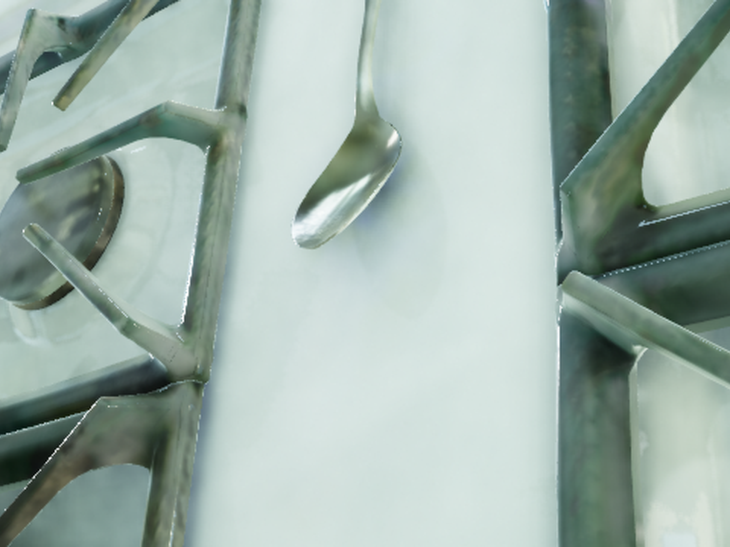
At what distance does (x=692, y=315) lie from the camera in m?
0.300

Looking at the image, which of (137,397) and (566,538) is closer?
(566,538)

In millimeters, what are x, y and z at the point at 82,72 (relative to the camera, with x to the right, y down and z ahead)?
(-124, -89, 508)

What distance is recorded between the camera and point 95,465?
39.6cm

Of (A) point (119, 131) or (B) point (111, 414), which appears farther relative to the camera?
(A) point (119, 131)

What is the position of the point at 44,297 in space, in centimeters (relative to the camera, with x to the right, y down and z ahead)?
(-14.5, 1.1, 52.1)

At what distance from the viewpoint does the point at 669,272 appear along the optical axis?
0.304 metres

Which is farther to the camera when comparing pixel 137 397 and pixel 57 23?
pixel 57 23

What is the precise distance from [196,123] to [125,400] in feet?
0.400

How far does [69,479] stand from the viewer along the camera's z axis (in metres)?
0.395

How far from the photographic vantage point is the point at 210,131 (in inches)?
18.07

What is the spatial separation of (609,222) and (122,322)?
180mm

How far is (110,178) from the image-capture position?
1.727ft

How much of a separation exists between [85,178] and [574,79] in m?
0.263

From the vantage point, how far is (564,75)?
0.358 m

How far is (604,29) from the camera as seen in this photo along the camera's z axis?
1.198 feet
